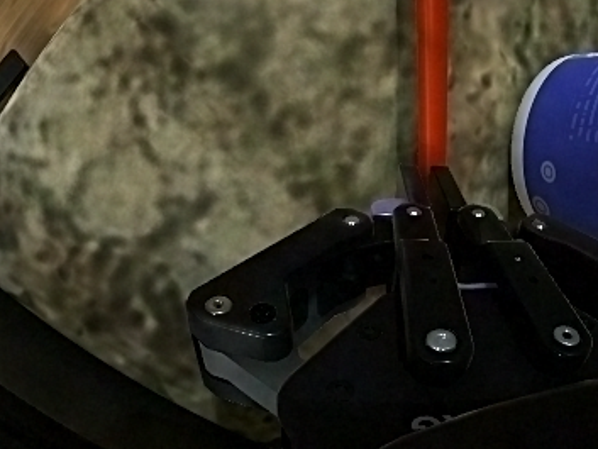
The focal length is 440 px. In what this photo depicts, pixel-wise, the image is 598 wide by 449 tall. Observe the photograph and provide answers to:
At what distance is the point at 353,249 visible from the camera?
0.121 metres

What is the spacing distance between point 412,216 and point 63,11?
1052mm

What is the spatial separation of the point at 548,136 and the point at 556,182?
0.070 feet

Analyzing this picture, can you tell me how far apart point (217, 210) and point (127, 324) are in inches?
2.65

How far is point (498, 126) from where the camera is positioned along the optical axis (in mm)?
203

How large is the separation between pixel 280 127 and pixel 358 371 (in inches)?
4.89

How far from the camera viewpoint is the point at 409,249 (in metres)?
0.101

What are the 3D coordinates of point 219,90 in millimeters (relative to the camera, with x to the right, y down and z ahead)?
(-33, -54, 173)

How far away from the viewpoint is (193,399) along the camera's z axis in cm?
20.4

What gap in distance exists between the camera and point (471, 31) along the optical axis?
0.188m

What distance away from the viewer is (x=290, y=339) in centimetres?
8.9

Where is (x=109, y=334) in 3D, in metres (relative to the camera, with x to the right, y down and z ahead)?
(-0.087, 0.051, 0.188)

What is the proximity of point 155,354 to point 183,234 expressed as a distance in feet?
0.198

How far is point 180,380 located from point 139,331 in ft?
0.103

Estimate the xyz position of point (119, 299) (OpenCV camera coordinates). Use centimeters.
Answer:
(-8.0, 3.4, 18.5)

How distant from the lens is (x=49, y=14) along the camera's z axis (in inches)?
33.29

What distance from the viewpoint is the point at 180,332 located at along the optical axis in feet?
0.638

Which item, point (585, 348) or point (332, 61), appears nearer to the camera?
point (585, 348)

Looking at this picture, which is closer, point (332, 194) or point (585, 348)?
point (585, 348)

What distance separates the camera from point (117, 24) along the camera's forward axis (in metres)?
0.158
